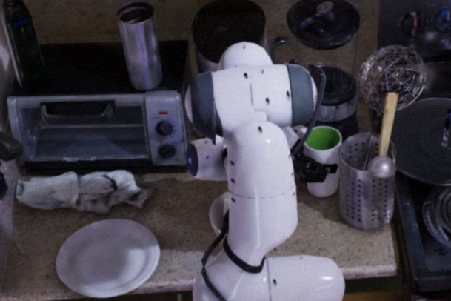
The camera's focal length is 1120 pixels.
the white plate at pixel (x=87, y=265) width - 0.22 m
